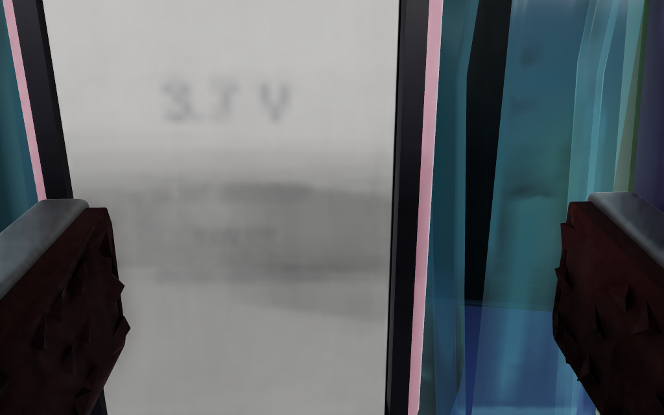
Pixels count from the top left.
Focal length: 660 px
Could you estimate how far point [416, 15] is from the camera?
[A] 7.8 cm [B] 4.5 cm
A
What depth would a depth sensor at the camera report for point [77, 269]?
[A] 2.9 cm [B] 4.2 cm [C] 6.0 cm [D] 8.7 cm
C
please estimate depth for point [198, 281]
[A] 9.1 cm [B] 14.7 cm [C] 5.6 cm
A
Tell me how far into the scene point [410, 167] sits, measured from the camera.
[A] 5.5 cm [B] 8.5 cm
B
